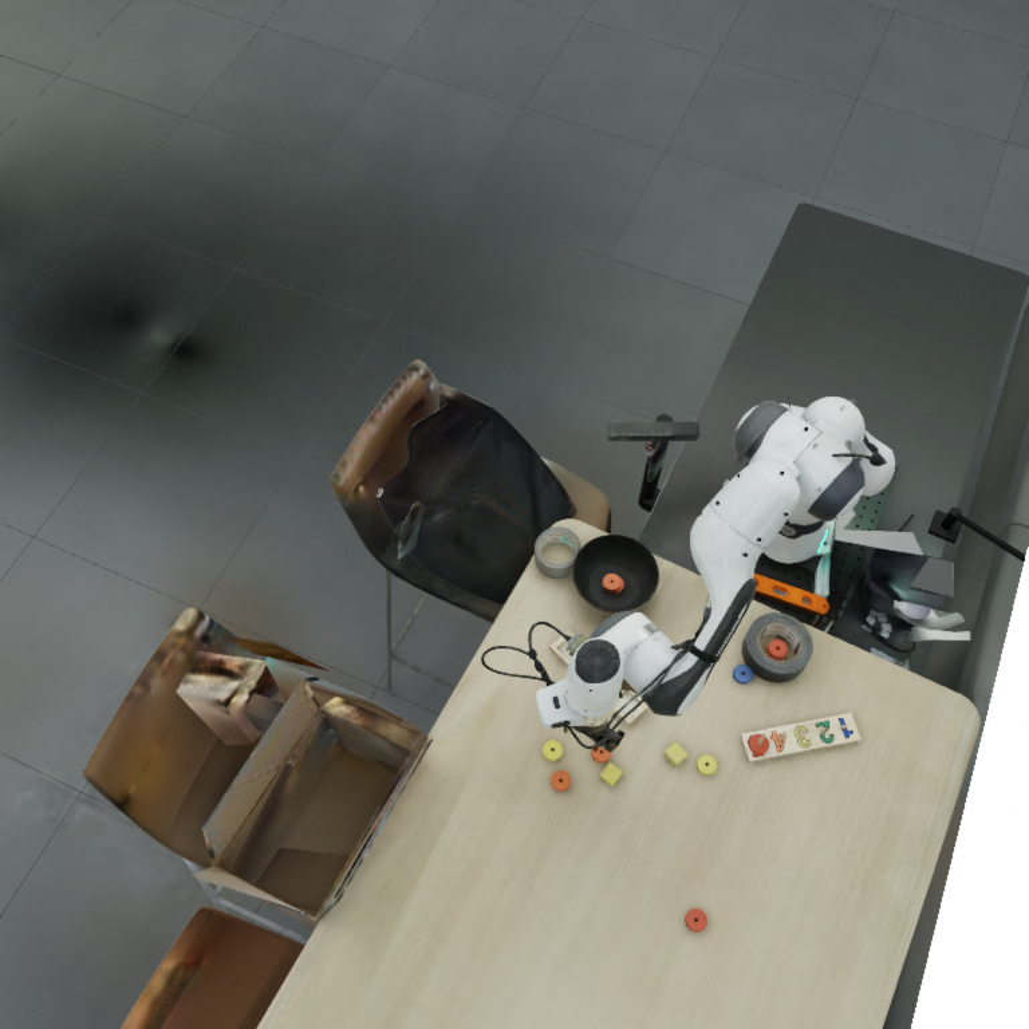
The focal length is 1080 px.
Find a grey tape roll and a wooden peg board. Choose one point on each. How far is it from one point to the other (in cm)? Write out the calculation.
Grey tape roll: at (752, 639), depth ≈ 207.5 cm
Wooden peg board: at (783, 746), depth ≈ 200.7 cm
Offset across the image ≈ 19.5 cm
Depth offset = 207.5 - 200.7 = 6.8 cm
Straight-line distance = √(offset across the image² + depth offset²) = √(19.5² + 6.8²) = 20.7 cm
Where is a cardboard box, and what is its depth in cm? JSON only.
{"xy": [367, 759], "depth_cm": 224.1}
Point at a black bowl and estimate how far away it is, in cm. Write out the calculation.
Position in the image: (592, 571)
Edge pixels: (572, 574), (658, 574)
Size in the image = 658 - 572 = 86 px
Actual size ≈ 17.0 cm
Distance from the camera = focal length · actual size / size in the image = 1080 · 17.0 / 86 = 213.5 cm
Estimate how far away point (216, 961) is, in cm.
192.6
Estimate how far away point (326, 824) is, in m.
2.200
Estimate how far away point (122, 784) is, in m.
2.062
